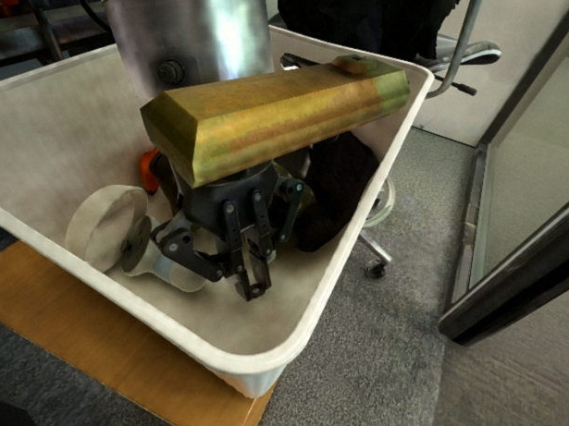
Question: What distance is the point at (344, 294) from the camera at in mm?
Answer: 1053 mm

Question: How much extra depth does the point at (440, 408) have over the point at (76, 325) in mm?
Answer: 547 mm

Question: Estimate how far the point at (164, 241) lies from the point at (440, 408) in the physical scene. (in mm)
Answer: 989 mm

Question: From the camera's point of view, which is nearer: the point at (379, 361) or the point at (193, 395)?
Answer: the point at (193, 395)

